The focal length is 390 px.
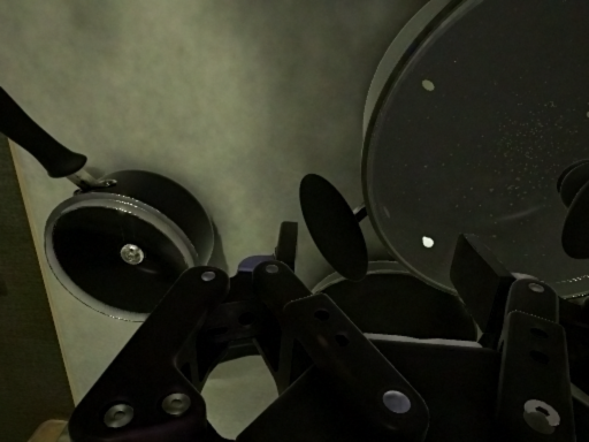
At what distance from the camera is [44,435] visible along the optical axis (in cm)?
152.6

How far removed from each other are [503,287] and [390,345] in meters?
0.056

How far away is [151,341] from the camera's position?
0.282 ft

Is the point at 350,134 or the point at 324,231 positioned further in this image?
the point at 350,134

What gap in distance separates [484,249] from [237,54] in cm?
26.6

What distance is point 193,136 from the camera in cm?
37.1

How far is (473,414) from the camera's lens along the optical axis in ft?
0.246

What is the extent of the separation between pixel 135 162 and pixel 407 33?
281 millimetres

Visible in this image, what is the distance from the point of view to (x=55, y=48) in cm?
34.0

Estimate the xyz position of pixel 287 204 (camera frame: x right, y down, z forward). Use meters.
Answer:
(-0.008, -0.017, 0.401)

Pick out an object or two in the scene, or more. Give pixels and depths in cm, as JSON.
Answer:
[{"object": "large black pot", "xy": [342, 236], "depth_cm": 28.5}, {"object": "small black saucepan", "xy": [193, 223], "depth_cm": 37.2}, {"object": "small glass lid", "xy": [104, 239], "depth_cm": 37.7}]

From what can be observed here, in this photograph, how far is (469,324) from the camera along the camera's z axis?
1.384ft

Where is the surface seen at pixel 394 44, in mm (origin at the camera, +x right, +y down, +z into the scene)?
(72, -128, 280)

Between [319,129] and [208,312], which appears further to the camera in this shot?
[319,129]

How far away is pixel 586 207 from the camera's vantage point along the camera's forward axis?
0.599 feet

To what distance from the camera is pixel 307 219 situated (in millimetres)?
278

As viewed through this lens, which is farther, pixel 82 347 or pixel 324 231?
pixel 82 347

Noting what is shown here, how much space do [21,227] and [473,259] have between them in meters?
1.214
